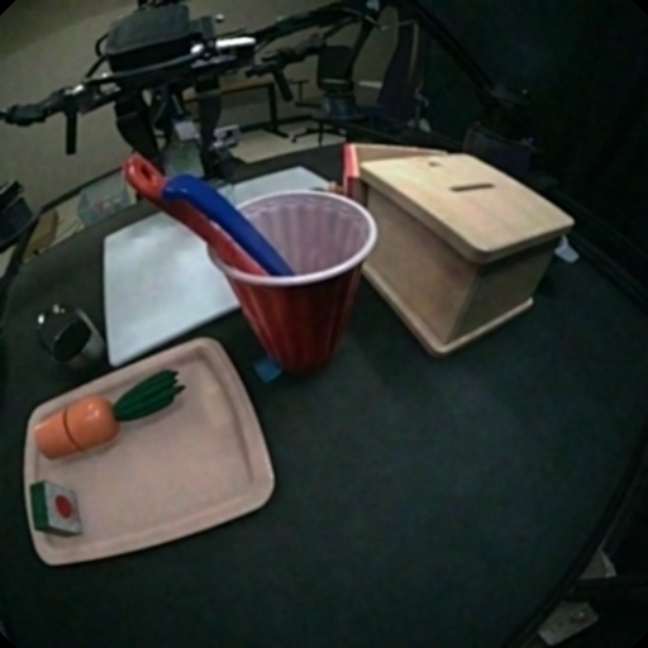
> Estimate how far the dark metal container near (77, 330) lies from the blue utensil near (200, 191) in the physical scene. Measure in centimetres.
24.8 centimetres
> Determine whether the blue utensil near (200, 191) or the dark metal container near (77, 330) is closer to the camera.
the blue utensil
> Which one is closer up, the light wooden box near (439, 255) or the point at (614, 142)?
the light wooden box near (439, 255)
